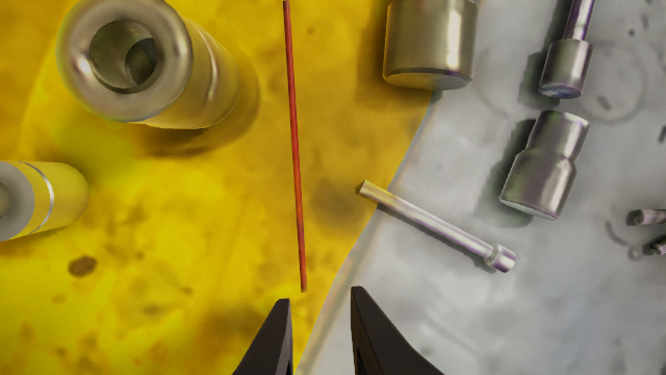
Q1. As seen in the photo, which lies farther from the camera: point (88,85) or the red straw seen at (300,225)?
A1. The red straw seen at (300,225)

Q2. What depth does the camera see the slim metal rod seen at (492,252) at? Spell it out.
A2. Fifteen centimetres

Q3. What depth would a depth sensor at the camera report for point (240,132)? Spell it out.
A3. Fifteen centimetres

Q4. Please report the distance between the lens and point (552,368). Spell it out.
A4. Sixteen centimetres

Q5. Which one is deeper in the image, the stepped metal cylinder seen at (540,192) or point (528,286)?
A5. Point (528,286)

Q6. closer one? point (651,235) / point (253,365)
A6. Point (253,365)

